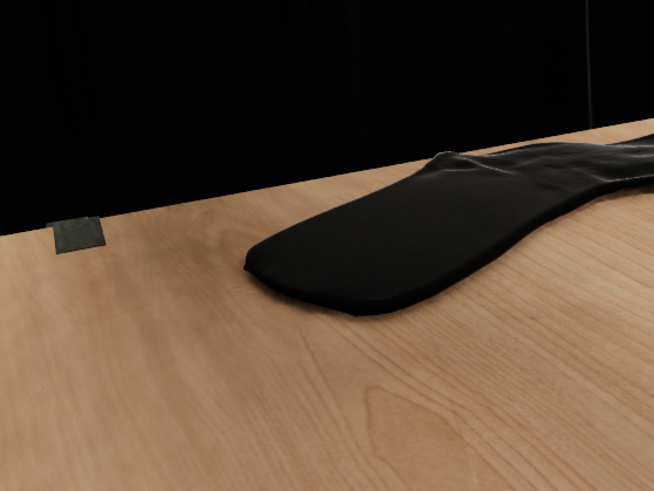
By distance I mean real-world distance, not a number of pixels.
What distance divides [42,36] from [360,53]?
48.4cm

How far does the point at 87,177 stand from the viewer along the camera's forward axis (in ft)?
4.74

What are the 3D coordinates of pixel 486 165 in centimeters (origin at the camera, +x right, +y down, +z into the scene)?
(7.4, -3.7, 44.4)

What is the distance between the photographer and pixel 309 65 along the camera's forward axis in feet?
4.49

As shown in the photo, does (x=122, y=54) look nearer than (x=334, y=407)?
No

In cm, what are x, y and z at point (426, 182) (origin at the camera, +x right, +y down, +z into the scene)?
(4.4, -2.8, 42.3)

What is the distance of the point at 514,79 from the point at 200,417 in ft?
4.26

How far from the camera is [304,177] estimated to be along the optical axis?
144.3 centimetres

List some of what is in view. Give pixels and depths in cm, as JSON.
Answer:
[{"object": "black sock", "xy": [410, 232], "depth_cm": 36.5}]

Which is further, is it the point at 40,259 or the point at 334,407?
the point at 40,259

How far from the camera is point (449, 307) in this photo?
314 millimetres

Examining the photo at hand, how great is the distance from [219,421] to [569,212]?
0.626ft

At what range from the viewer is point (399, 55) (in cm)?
141.1

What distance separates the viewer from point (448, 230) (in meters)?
0.36

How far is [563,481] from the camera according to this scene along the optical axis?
22.5 centimetres

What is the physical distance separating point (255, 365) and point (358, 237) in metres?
0.09

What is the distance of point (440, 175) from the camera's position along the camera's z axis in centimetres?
43.2

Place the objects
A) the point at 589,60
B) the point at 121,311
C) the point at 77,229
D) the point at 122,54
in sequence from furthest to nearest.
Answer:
the point at 589,60
the point at 122,54
the point at 77,229
the point at 121,311
